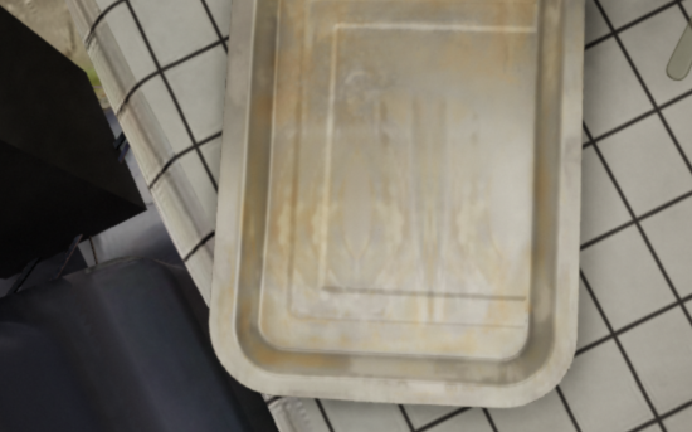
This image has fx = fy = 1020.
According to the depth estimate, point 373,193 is 54 centimeters from the camera.
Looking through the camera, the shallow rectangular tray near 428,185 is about 54 centimeters away.
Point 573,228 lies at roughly 51 centimeters from the camera.
